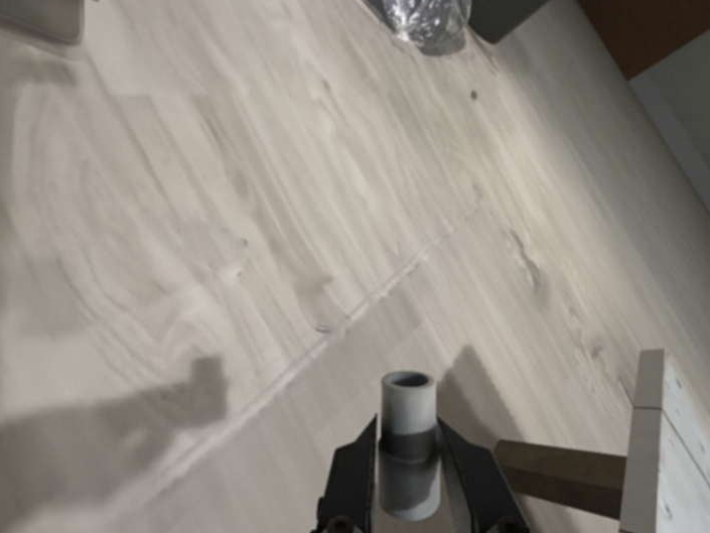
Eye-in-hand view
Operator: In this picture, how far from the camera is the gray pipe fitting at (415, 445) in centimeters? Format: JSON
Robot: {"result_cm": 11.1}
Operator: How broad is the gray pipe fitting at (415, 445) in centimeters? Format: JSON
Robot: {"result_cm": 2.2}
